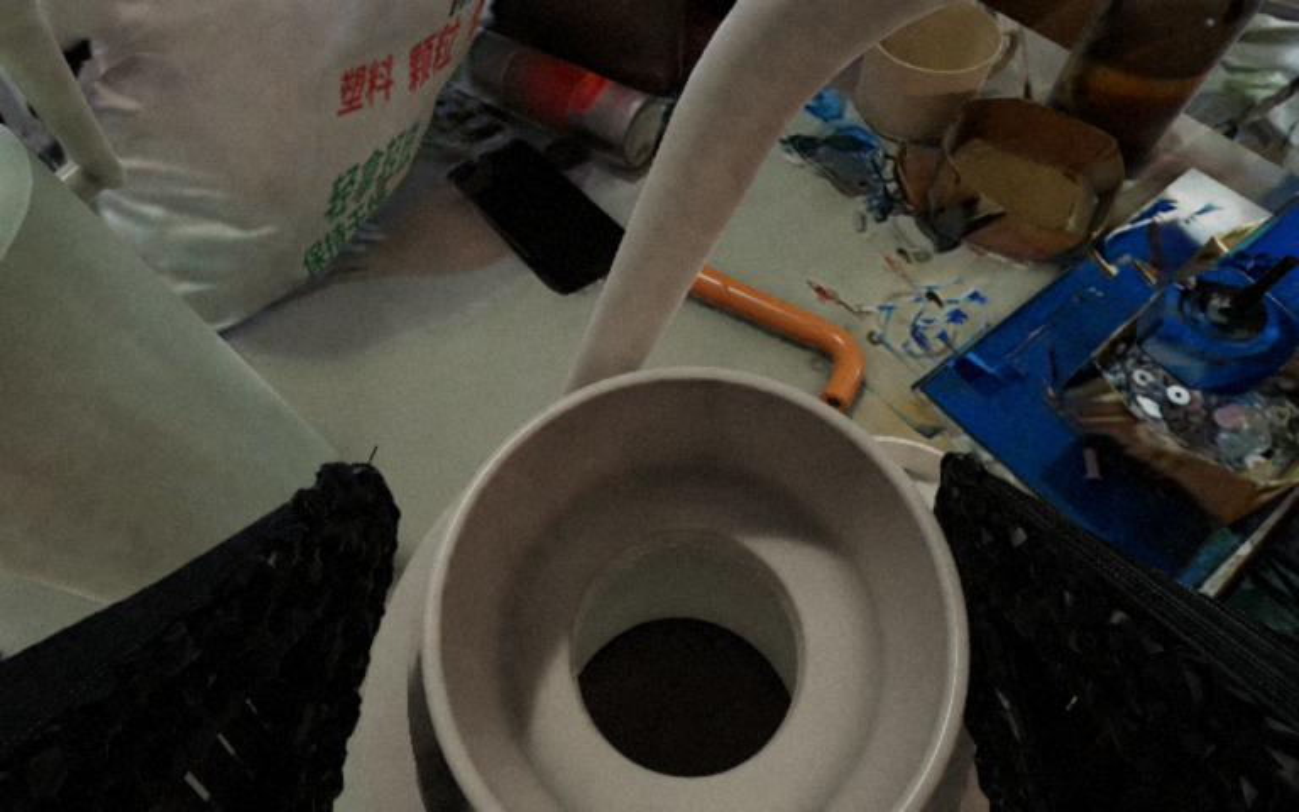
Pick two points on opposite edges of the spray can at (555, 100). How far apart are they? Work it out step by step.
Actual size ≈ 5.9 cm
Edges: (544, 128), (571, 64)
Size in pixels = sqrt((571 - 544)^2 + (128 - 64)^2) = 69 px
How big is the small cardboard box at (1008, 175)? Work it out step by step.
Actual size ≈ 14.1 cm
Edges: (940, 148), (1110, 216)
Size in pixels = sqrt((1110 - 940)^2 + (216 - 148)^2) = 183 px
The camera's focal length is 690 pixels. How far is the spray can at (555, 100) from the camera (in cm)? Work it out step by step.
Depth = focal length * actual size / size in pixels = 690 * 5.9 / 69 = 59.0 cm
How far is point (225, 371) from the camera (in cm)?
34.5
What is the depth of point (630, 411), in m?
0.113
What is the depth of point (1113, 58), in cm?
53.2
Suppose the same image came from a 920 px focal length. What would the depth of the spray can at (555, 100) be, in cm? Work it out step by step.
Depth = focal length * actual size / size in pixels = 920 * 5.9 / 69 = 78.7 cm
